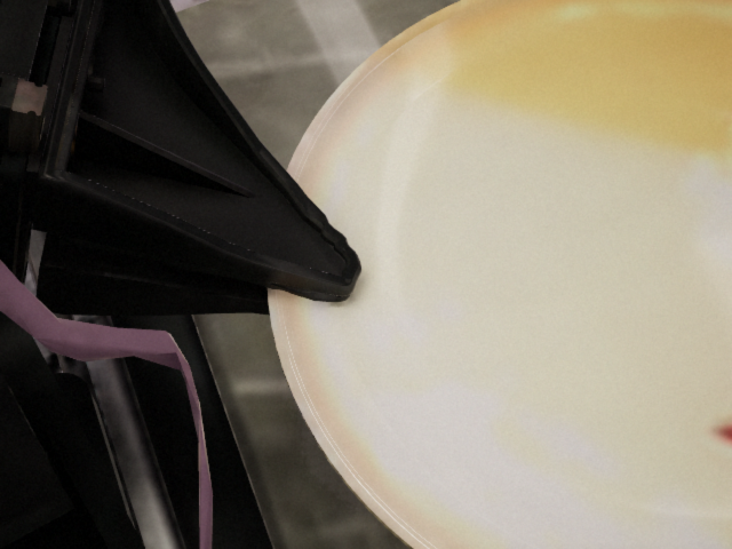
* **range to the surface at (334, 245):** 15.7 inches
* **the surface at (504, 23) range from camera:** 17.7 inches
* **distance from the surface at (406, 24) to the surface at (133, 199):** 8.8 inches
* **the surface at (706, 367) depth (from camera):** 15.4 inches
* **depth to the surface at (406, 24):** 22.6 inches
